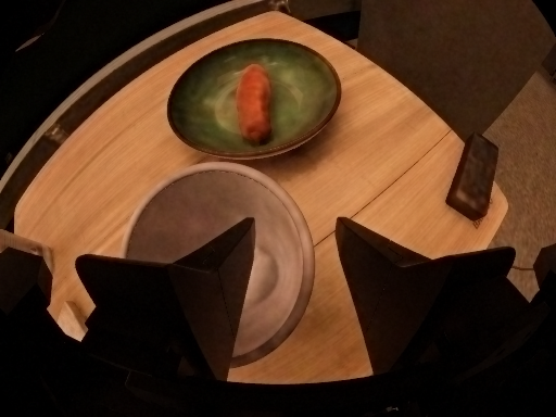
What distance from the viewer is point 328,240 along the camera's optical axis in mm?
215

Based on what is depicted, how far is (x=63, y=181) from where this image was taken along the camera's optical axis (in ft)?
0.923

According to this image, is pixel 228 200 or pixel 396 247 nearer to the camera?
pixel 396 247

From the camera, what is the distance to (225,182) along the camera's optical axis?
0.125m

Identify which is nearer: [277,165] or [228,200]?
[228,200]

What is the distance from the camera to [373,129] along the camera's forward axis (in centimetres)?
25.3

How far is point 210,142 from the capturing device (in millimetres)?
240

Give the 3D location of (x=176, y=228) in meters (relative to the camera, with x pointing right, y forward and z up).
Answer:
(-0.067, 0.140, -0.013)

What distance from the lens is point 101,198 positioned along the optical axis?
0.258 m

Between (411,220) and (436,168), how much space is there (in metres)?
0.082

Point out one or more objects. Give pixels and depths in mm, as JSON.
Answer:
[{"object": "dark oblong block", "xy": [481, 154], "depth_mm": 203}]

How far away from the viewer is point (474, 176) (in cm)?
19.5

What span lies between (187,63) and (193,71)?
0.387ft

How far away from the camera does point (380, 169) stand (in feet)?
0.770

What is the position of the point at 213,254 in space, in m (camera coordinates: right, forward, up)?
(-0.020, 0.067, -0.014)

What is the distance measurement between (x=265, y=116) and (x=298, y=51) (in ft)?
0.415

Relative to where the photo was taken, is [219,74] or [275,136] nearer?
[275,136]

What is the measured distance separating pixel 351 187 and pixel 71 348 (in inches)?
9.62
